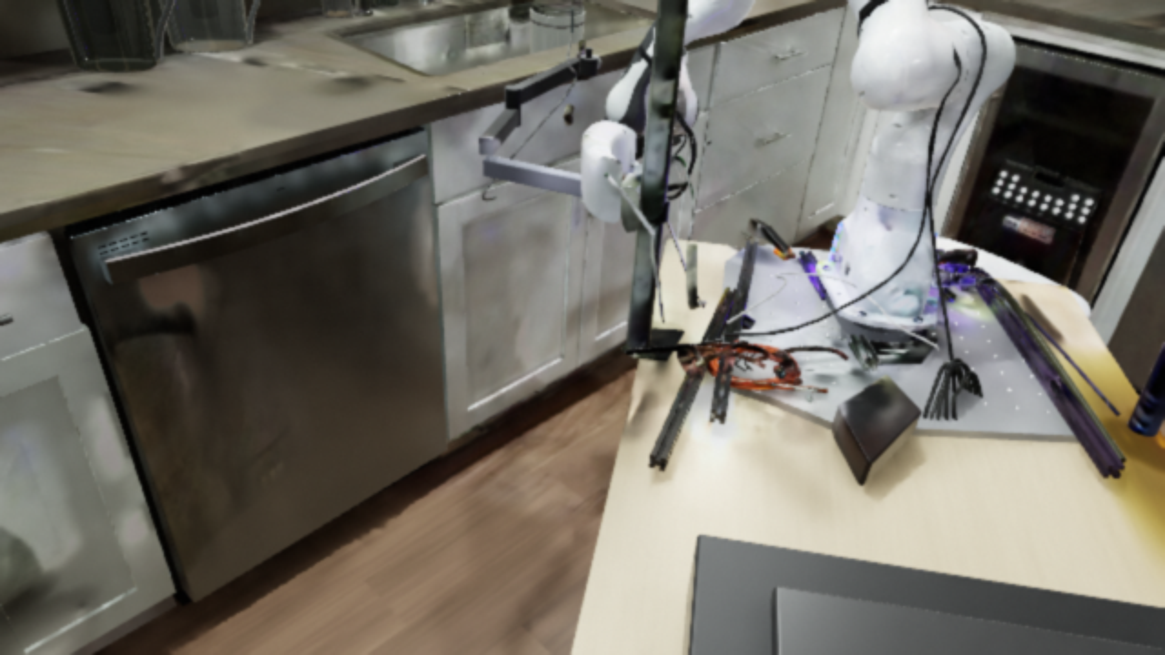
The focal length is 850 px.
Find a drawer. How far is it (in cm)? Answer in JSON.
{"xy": [807, 53], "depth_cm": 228.4}
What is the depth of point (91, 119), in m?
1.343
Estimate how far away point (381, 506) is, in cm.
193.6
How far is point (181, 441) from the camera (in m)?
1.417
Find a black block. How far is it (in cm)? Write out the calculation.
Position in the image: (892, 419)
Endpoints: (844, 401), (895, 451)
Apparent span = √((895 − 844)² + (451 − 401)²) = 71 px
Physical span ≈ 8.3 cm
Distance from the camera = focal length × physical span ÷ apparent span = 850 × 8.3 ÷ 71 = 99.4 cm
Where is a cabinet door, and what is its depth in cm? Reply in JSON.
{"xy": [488, 264], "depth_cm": 180.6}
